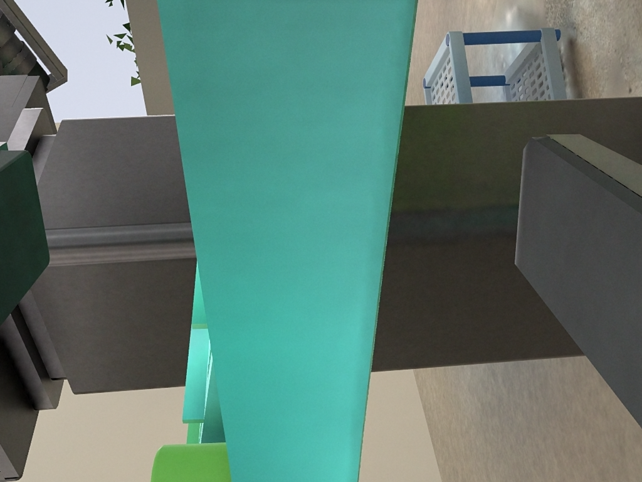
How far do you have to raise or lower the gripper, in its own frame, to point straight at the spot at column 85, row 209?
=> down: 11.7cm
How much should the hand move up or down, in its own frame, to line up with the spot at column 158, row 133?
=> down: 8.9cm
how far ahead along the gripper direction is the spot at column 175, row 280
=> 30.0cm
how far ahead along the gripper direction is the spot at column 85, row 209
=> 31.9cm
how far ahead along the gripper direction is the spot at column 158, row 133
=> 40.3cm
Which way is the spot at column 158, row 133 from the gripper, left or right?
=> left
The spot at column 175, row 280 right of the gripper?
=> no
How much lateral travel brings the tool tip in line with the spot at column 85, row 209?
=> left: 12.9cm
